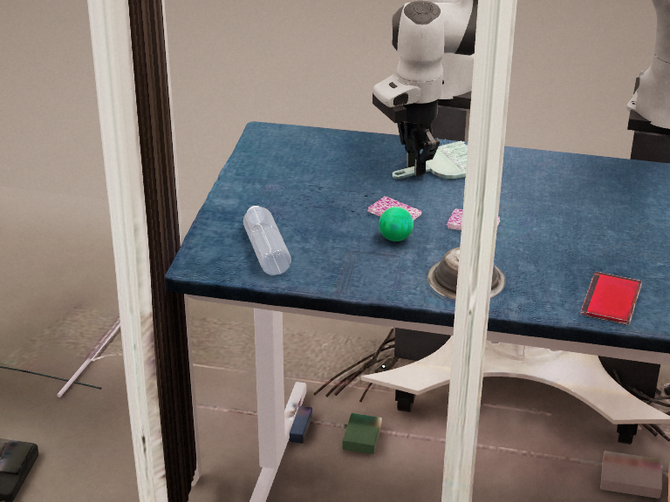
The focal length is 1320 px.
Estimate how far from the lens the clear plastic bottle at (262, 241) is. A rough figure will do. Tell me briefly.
Approximately 8 ft.
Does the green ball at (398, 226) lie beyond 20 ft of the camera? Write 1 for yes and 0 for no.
0
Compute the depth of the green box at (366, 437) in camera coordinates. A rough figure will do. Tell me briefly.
Looks like 10 ft.
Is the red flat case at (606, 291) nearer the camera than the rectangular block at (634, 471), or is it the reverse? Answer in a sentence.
The red flat case sits closer.
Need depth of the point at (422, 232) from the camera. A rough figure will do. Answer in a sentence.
It's 8 ft away.
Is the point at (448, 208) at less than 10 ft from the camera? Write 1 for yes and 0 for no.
1
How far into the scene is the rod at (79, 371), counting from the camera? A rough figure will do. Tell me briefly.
Around 11 ft.
